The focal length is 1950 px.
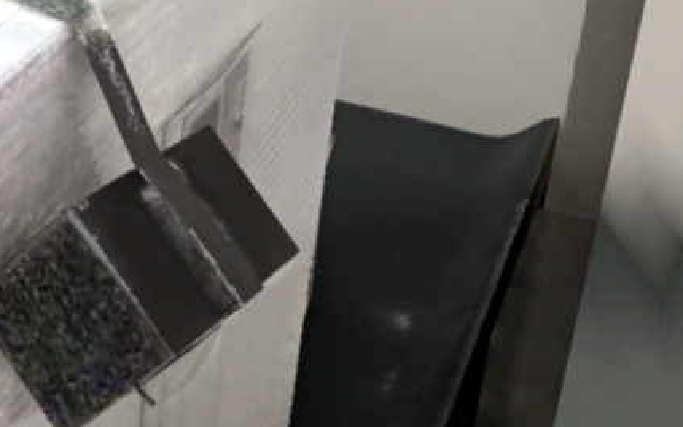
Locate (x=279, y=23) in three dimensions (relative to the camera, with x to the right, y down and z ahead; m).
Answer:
(-0.026, -0.079, 0.805)

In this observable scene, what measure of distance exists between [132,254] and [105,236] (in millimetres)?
11

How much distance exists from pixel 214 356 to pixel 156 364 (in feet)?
0.883

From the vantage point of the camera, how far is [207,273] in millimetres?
625

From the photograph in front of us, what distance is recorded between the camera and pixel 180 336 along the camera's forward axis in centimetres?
59.6

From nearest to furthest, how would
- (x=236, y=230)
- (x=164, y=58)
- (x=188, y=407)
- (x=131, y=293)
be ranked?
(x=131, y=293), (x=236, y=230), (x=164, y=58), (x=188, y=407)

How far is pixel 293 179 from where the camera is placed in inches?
35.67

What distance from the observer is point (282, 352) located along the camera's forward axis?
0.995 m

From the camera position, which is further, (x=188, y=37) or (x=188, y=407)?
(x=188, y=407)

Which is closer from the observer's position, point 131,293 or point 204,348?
point 131,293

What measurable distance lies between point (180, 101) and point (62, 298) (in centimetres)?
14.5

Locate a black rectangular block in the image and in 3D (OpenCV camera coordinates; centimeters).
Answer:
(74, 300), at (-8.2, 2.7, 59.6)

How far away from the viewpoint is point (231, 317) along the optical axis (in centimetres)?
87.9

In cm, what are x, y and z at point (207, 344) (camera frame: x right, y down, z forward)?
(-5.8, 5.7, 84.8)

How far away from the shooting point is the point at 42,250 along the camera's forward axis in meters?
0.597

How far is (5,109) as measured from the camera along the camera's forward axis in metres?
0.594

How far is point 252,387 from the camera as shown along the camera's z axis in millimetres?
957

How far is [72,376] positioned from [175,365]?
221 millimetres
